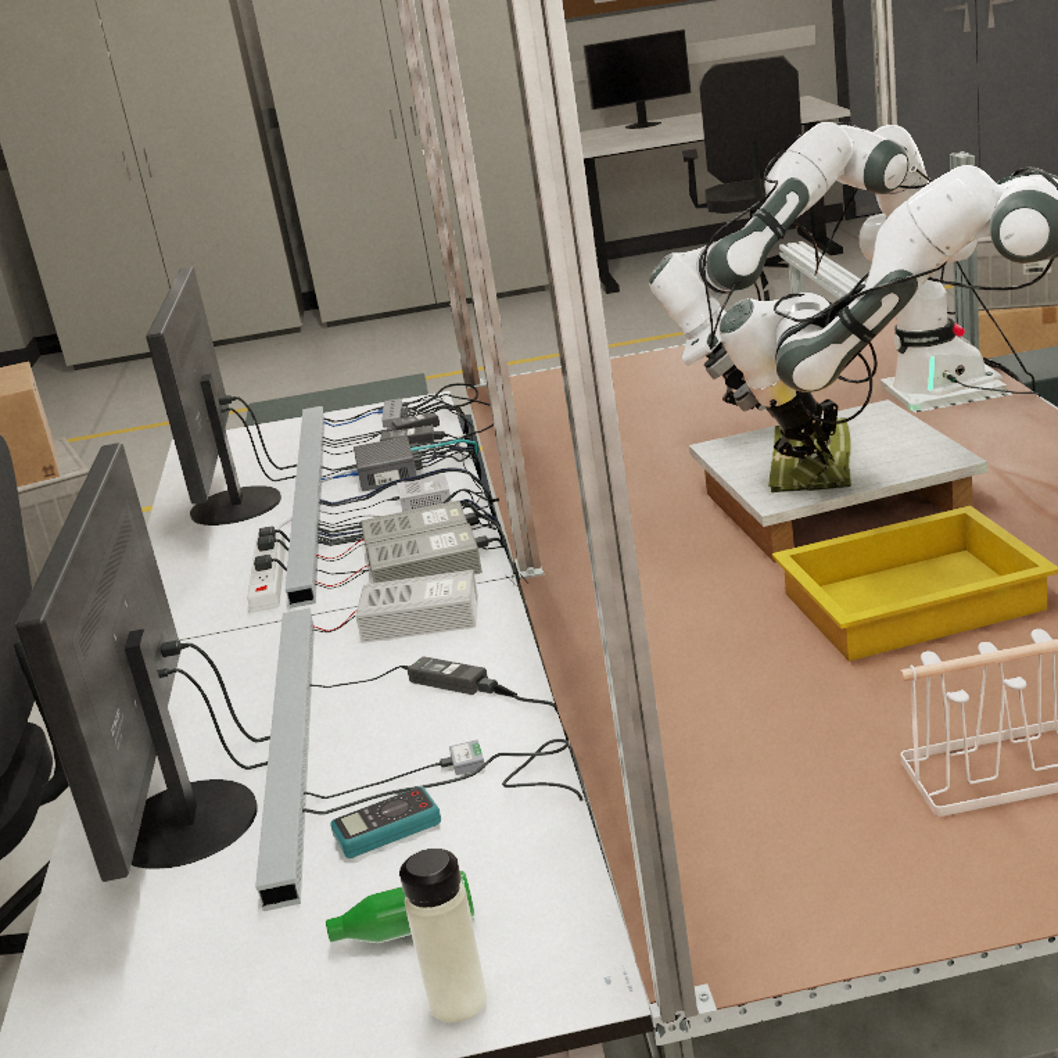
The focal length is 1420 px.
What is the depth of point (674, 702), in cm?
212.6
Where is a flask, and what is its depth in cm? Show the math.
Location: (452, 976)
Endpoints: (424, 850), (462, 1020)
Size in the image = √((462 - 424)² + (1020 - 850)²) = 174 px
Actual size ≈ 20.2 cm
Depth = focal length × actual size / size in the image = 1420 × 20.2 / 174 = 164.9 cm
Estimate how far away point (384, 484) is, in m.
3.078
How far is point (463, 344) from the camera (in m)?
3.644
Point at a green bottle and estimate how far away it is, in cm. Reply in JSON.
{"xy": [382, 921], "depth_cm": 169.0}
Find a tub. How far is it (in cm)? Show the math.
Location: (904, 588)
Endpoints: (800, 610), (1035, 551)
Size in the image = √((1035 - 800)² + (610 - 551)²) = 242 px
Actual size ≈ 38.3 cm
Depth = focal length × actual size / size in the image = 1420 × 38.3 / 242 = 224.7 cm
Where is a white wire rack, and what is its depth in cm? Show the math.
Location: (987, 657)
Endpoints: (987, 642), (1019, 799)
Size in the image = √((1019 - 987)² + (799 - 642)²) = 160 px
Actual size ≈ 20.3 cm
Depth = focal length × actual size / size in the image = 1420 × 20.3 / 160 = 180.2 cm
